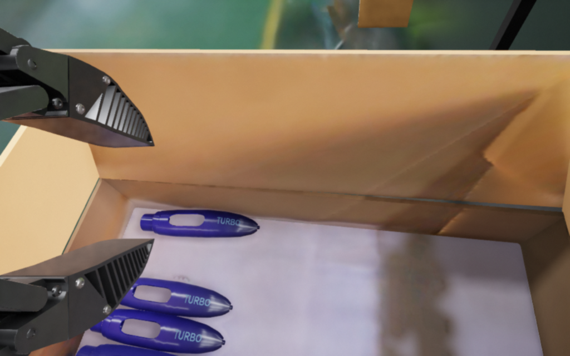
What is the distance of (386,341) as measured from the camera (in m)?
0.35

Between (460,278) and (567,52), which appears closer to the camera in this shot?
(567,52)

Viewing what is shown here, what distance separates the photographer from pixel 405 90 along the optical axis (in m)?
0.23

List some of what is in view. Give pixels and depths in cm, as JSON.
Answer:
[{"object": "blue-purple plastic casing", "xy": [237, 226], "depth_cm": 42.6}]

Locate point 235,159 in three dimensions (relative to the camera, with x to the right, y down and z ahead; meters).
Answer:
(-0.051, -0.019, 0.336)

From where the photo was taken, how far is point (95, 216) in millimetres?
409

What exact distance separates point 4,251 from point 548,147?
440mm

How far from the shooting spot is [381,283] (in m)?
0.39

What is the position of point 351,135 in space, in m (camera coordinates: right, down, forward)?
(0.058, -0.037, 0.280)

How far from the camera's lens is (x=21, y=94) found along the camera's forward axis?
0.311 feet

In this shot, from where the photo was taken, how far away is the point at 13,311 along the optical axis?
102 mm

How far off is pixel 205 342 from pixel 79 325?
11.09 inches

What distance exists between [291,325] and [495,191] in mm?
262

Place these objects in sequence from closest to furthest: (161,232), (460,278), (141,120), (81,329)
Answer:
(81,329), (141,120), (460,278), (161,232)

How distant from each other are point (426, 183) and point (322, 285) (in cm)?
17.2

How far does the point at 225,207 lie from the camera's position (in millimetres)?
437

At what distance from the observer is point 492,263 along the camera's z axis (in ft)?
1.25

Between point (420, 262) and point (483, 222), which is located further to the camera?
point (420, 262)
